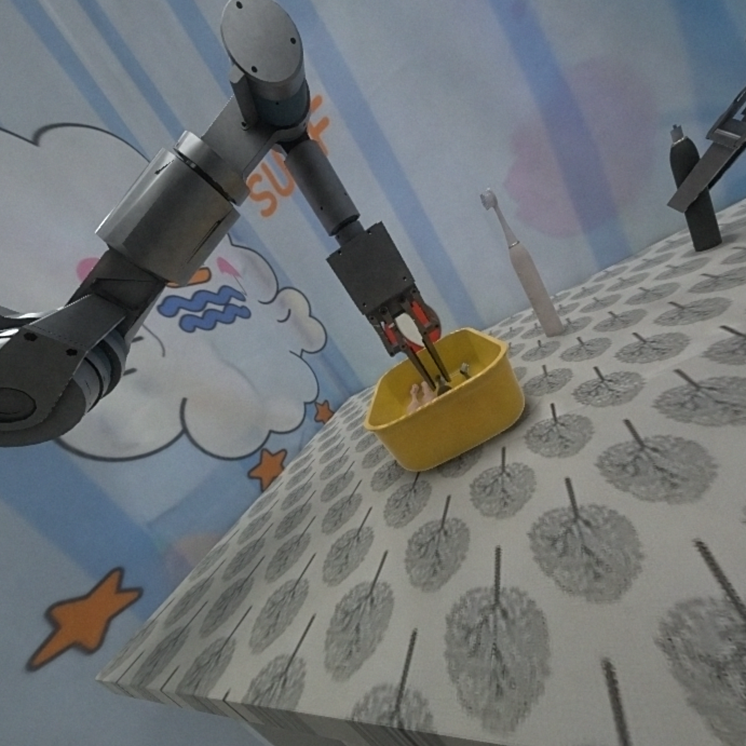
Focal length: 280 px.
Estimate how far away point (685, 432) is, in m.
0.161
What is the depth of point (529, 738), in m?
0.096
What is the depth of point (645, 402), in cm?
19.7
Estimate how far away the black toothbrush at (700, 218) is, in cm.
34.9
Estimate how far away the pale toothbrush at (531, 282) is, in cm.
37.4
